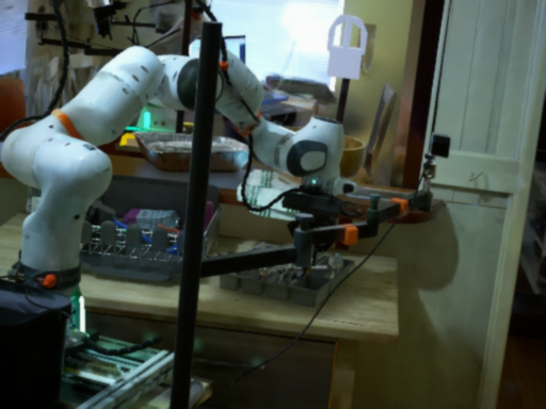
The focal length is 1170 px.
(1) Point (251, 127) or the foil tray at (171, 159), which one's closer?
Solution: Point (251, 127), I think.
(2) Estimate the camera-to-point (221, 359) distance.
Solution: About 2.7 meters from the camera.
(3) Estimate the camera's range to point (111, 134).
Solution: About 2.2 meters.
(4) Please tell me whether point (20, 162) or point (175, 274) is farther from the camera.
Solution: Point (175, 274) is the more distant one.
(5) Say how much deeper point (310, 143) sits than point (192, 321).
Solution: Around 0.8 meters, I think.
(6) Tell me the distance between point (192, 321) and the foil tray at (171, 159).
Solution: ~1.4 meters
